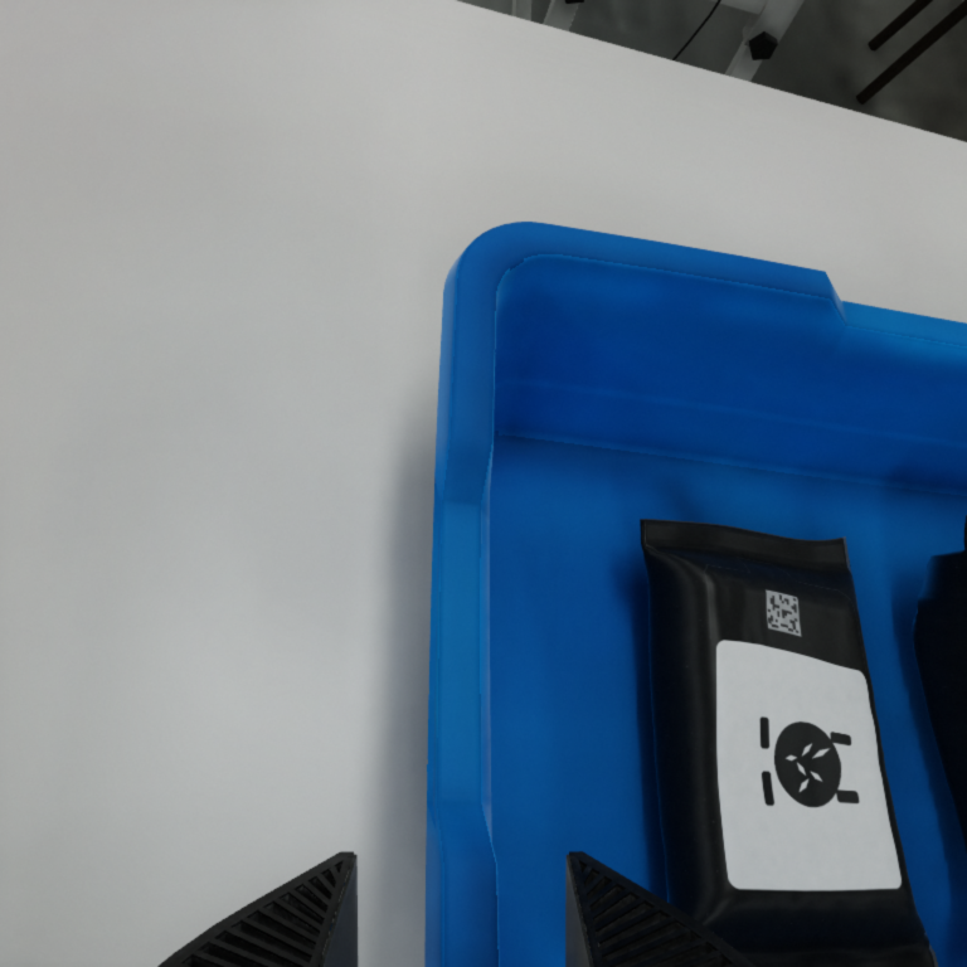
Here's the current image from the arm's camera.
gripper approach offset of pixel <453, 395> (cm) ... 5.4
pixel <438, 220> distance from fingertips (cm) ... 25.2
pixel <453, 395> offset from gripper (L/R) (cm) ... left: 0.3
Tool tip up/down in camera frame to pixel <453, 395> ... up
camera range to pixel <345, 792> (cm) ... 24.6
pixel <345, 792> sideways correction (cm) ... left: 3.4
